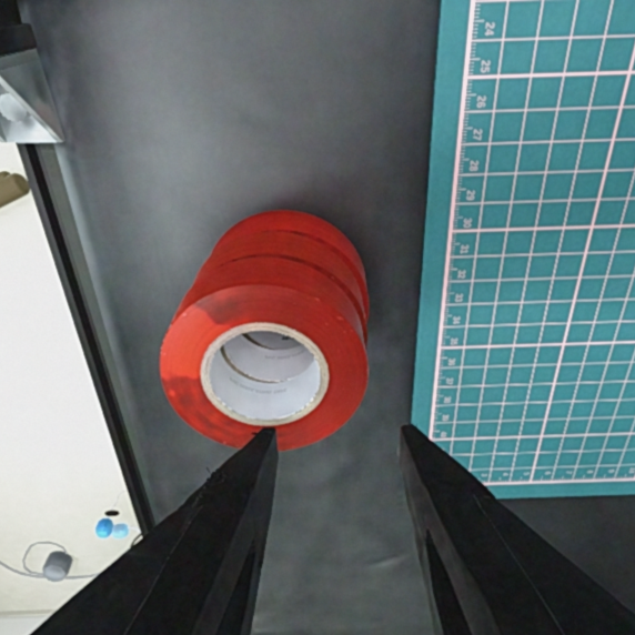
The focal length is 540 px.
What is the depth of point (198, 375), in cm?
15.6
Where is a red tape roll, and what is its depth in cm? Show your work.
Pixel: (247, 290)
Opposite edges: (161, 354), (366, 354)
Apparent span = 366 - 161 = 205 px
True span: about 5.8 cm
Depth = focal length * true span / apparent span = 540 * 5.8 / 205 = 15.3 cm
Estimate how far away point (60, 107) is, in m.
0.170
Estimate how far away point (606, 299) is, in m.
0.207
